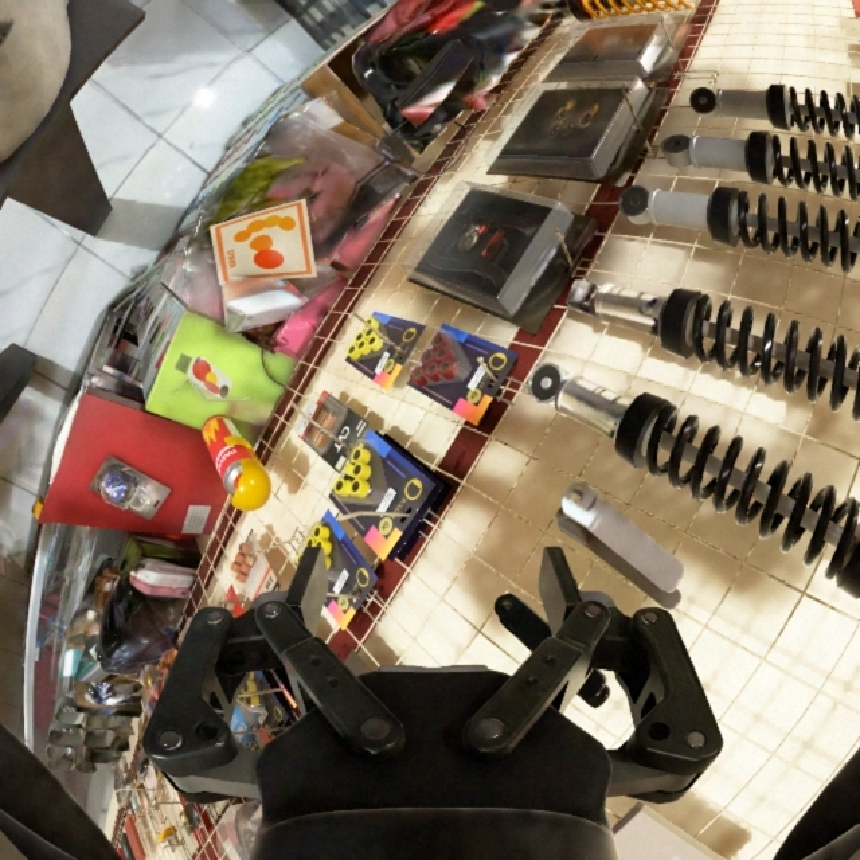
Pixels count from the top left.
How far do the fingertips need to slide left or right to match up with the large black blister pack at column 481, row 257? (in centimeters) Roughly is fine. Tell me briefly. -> 6 centimetres to the right, roughly.
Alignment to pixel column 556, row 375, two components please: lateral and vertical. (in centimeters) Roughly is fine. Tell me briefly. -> You'd go 10 centimetres to the right and 4 centimetres up.
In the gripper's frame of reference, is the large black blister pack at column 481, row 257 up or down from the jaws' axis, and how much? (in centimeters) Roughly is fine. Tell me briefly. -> Go 14 centimetres up.
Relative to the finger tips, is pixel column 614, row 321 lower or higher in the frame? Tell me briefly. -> In the frame, pixel column 614, row 321 appears higher than the finger tips.
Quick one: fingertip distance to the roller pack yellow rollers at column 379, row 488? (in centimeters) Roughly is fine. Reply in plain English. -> About 25 centimetres from the roller pack yellow rollers at column 379, row 488.
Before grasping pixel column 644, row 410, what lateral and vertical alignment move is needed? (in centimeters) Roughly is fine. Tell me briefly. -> Move 14 centimetres to the right and 3 centimetres up.
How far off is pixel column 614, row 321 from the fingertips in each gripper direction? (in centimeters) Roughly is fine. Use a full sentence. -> Travel 15 centimetres to the right, 8 centimetres up and 18 centimetres forward.
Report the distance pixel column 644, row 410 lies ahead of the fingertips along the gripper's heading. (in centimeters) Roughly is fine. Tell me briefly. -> About 10 centimetres, forward only.
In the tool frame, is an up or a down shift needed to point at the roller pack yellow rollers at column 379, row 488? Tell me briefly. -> You'd move down.
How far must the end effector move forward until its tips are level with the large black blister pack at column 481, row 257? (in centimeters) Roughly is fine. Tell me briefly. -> 35 centimetres in the pointing direction.
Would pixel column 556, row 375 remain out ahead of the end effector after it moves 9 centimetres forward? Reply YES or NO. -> YES
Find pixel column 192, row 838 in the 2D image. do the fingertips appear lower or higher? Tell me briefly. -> The fingertips are higher in the 2D image.
